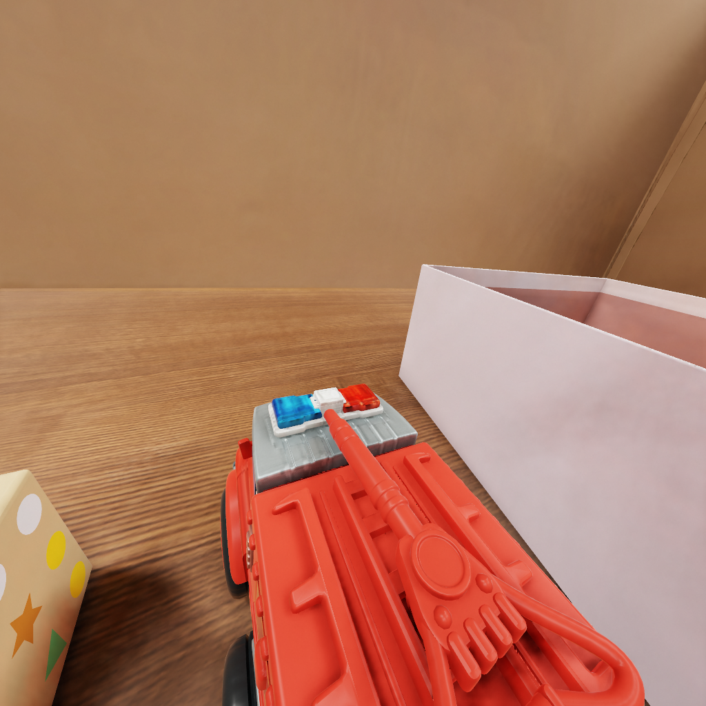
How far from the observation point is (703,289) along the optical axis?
632 millimetres

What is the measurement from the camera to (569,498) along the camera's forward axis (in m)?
0.093

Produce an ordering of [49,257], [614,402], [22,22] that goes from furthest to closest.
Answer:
[49,257], [22,22], [614,402]

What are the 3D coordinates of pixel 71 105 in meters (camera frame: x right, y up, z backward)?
(-0.292, 0.256, -0.272)

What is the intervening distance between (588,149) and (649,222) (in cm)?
33.3

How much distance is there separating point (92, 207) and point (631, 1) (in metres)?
0.919

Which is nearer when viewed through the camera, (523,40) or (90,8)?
(90,8)

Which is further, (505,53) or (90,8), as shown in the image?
(505,53)

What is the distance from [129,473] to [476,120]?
0.639 metres

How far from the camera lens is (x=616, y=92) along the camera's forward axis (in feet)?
1.730

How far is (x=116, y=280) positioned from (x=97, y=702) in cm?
42.2

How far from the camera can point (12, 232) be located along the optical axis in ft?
0.965

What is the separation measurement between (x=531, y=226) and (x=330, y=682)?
30.72 inches

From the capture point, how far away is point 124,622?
7.9 cm

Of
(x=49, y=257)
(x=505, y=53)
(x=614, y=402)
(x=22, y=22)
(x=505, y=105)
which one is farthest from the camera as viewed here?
(x=505, y=105)

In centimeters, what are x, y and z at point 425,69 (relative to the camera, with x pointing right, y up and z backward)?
(10.7, 41.5, -38.5)

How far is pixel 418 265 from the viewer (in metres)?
0.532

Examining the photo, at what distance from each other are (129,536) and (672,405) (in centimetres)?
17.9

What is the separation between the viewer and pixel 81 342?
8.70 inches

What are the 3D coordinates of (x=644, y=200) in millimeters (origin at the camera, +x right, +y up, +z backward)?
(785, 409, -705)

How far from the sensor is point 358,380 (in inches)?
8.38

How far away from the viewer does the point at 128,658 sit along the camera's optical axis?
0.073m

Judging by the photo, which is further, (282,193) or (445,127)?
(445,127)
